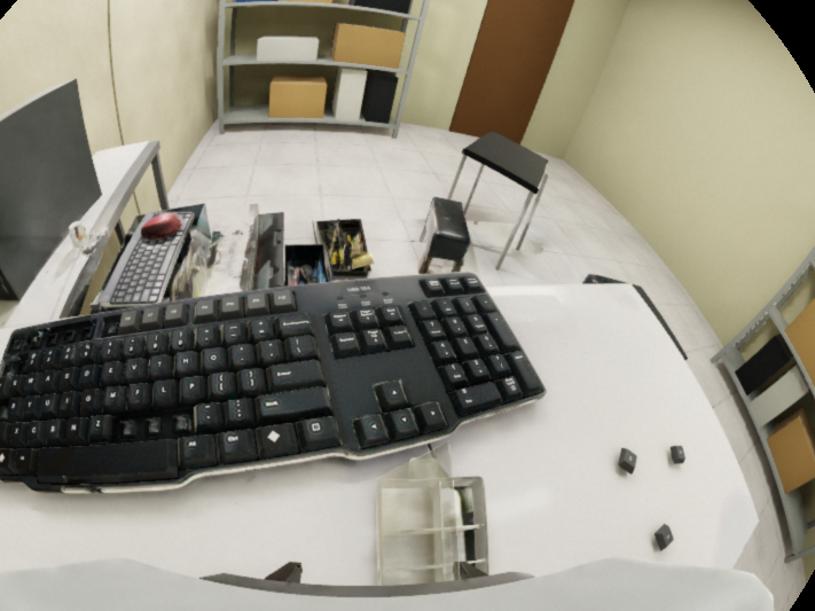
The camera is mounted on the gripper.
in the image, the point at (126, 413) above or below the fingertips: above
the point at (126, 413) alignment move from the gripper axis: left by 16.3 cm, up by 3.4 cm
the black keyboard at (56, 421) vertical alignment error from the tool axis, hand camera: up by 3.2 cm
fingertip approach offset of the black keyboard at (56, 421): 3.4 cm
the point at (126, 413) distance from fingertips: 17.9 cm
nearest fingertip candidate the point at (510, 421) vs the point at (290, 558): the point at (290, 558)
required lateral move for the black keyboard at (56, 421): left
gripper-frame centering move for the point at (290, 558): left by 4.9 cm, down by 3.5 cm
